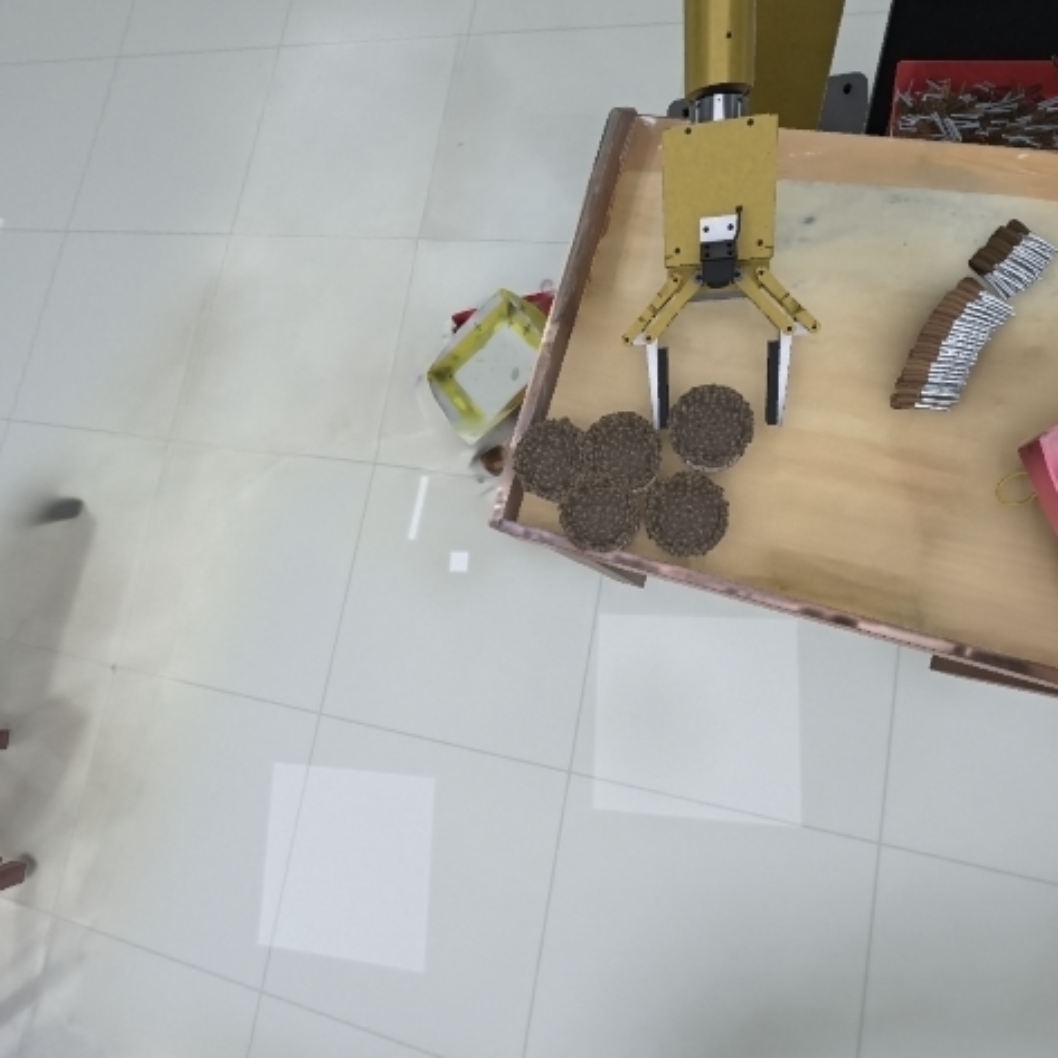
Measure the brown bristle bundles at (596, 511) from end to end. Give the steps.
True span ≈ 7.2 cm
Opposite edges: (559, 518), (639, 505)
Apparent span = √((639 - 559)² + (518 - 505)²) = 81 px
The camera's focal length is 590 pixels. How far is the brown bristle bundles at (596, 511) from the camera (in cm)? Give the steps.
Depth = focal length × true span / apparent span = 590 × 7.2 / 81 = 52.4 cm
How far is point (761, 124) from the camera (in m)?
0.422
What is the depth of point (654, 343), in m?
0.495
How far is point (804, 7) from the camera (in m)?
0.903
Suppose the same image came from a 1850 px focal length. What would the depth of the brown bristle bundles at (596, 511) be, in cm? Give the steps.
Depth = focal length × true span / apparent span = 1850 × 7.2 / 81 = 164.4 cm
